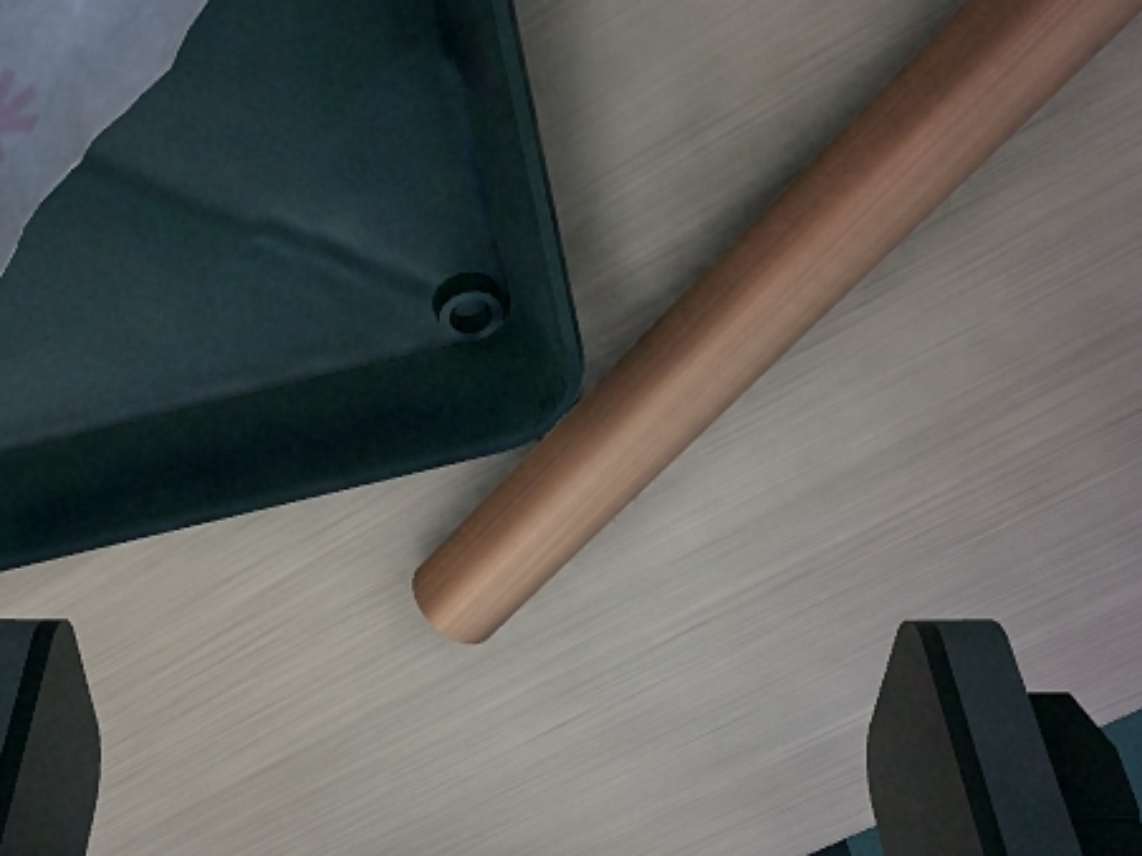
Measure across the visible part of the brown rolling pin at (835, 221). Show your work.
True span ≈ 2.3 cm
Edge pixels: (794, 179), (876, 264)
Span in the image = √((876 − 794)² + (264 − 179)²) = 118 px
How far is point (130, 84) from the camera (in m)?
0.161
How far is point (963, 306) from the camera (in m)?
0.342
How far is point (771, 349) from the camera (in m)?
0.310
